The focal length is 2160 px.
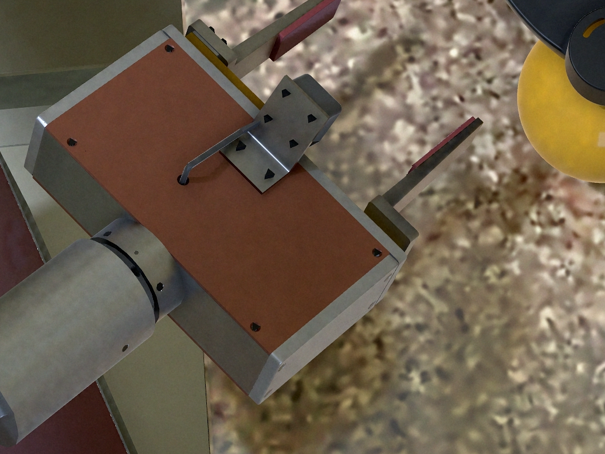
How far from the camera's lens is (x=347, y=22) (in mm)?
1090

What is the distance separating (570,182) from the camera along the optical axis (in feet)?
3.474

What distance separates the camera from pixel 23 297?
892 mm

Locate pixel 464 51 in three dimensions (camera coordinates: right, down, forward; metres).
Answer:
(0.081, -0.088, 1.083)

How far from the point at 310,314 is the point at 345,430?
0.400ft

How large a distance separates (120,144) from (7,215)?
741mm

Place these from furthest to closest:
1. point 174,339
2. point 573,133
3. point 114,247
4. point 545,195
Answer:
point 174,339, point 545,195, point 573,133, point 114,247

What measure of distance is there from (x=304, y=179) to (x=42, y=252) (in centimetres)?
76.5

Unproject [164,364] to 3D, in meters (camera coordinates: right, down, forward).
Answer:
(-0.123, 0.123, 1.939)

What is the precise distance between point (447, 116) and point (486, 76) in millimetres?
29

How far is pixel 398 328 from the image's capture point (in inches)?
40.94

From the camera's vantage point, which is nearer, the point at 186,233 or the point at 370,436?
the point at 186,233

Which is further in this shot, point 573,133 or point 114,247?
point 573,133

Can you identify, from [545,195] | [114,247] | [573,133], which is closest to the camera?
[114,247]

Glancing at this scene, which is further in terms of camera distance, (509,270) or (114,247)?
(509,270)

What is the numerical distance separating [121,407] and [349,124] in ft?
2.954

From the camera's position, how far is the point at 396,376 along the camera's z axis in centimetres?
103.2

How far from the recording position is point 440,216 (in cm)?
105.6

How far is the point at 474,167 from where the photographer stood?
3.489 ft

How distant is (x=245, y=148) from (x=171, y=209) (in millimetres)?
47

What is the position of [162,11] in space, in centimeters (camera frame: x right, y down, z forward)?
(-12.5, -19.3, 194.8)

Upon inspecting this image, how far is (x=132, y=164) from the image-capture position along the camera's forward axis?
0.935 m

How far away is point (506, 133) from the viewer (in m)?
1.068
